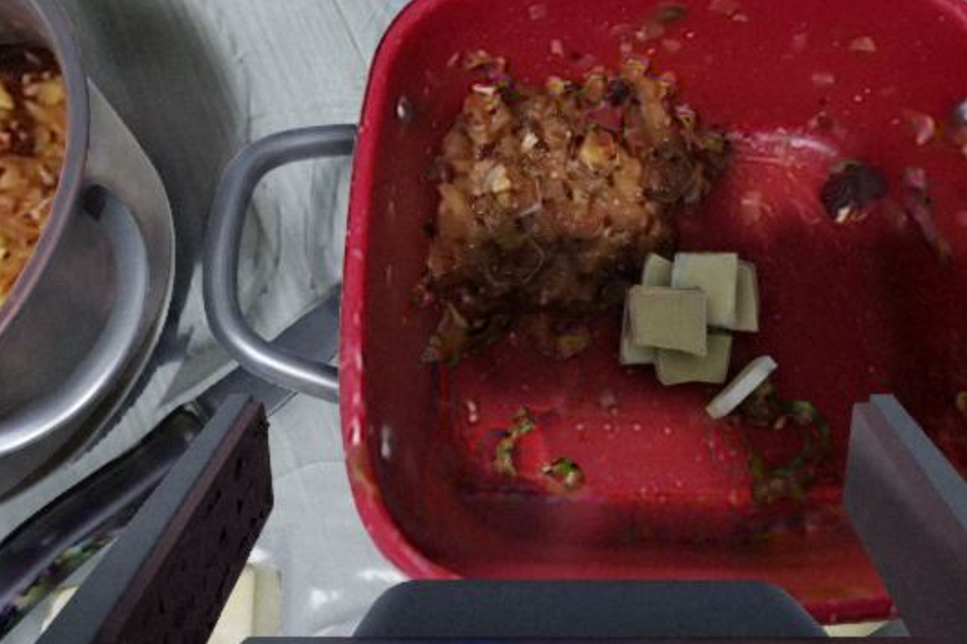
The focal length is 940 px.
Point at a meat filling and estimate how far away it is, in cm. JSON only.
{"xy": [497, 141], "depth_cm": 41.0}
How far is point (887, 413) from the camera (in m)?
0.144
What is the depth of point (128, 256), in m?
0.310
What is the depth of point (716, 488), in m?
0.386
